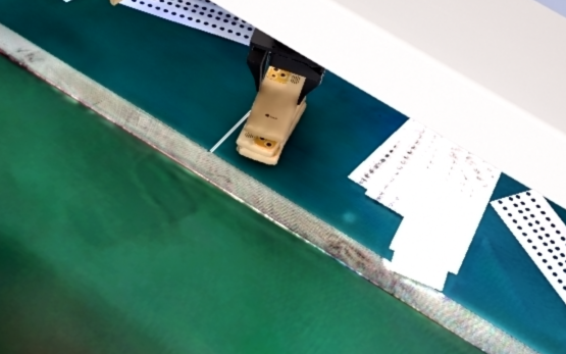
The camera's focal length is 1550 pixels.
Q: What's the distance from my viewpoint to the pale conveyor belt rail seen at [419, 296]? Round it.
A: Depth: 6 feet.
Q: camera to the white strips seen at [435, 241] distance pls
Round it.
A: 7 feet or so.
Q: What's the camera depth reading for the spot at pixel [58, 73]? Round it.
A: 7 feet, roughly.
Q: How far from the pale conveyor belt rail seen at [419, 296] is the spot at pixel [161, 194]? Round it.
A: They're about 1 foot apart.
